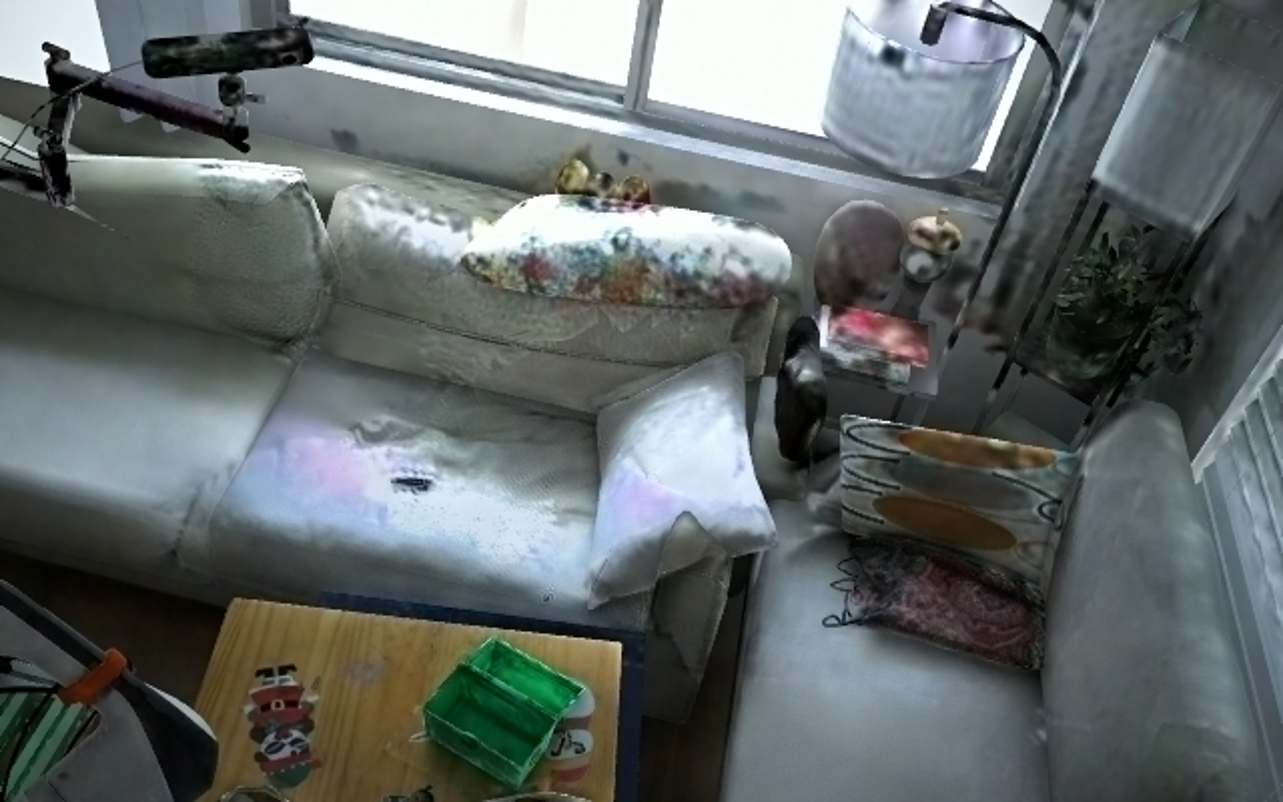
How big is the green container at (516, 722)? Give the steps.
Actual size ≈ 14.8 cm
Edge pixels: (467, 759), (529, 657)
Size in the image = √((529 - 467)² + (759 - 657)²) = 119 px
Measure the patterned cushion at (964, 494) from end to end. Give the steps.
Actual size ≈ 43.8 cm
Edge pixels: (842, 460), (1054, 519)
Size in the image = √((1054 - 842)² + (519 - 460)²) = 220 px
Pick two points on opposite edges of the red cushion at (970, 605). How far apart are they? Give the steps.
Actual size ≈ 38.8 cm
Edge pixels: (844, 578), (1044, 621)
Size in the image = √((1044 - 844)² + (621 - 578)²) = 205 px
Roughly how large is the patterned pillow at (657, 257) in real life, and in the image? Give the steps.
Actual size ≈ 66.5 cm
Edge pixels: (477, 236), (789, 273)
Size in the image = √((789 - 477)² + (273 - 236)²) = 314 px
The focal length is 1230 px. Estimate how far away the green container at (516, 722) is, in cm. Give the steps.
Depth = focal length · actual size / size in the image = 1230 · 14.8 / 119 = 153.0 cm
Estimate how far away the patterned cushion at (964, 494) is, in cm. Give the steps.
Depth = focal length · actual size / size in the image = 1230 · 43.8 / 220 = 244.9 cm
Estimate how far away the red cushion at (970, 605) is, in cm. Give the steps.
Depth = focal length · actual size / size in the image = 1230 · 38.8 / 205 = 232.8 cm
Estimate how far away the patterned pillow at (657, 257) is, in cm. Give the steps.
Depth = focal length · actual size / size in the image = 1230 · 66.5 / 314 = 260.5 cm
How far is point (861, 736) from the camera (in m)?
2.153
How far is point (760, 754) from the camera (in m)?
2.106
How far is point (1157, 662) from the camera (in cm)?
195.9
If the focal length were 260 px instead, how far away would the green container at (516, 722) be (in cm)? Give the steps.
Depth = focal length · actual size / size in the image = 260 · 14.8 / 119 = 32.3 cm
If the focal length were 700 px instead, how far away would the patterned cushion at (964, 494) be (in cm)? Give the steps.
Depth = focal length · actual size / size in the image = 700 · 43.8 / 220 = 139.4 cm
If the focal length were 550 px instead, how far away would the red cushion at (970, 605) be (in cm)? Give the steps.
Depth = focal length · actual size / size in the image = 550 · 38.8 / 205 = 104.1 cm
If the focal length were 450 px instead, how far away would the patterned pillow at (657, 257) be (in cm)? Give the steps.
Depth = focal length · actual size / size in the image = 450 · 66.5 / 314 = 95.3 cm
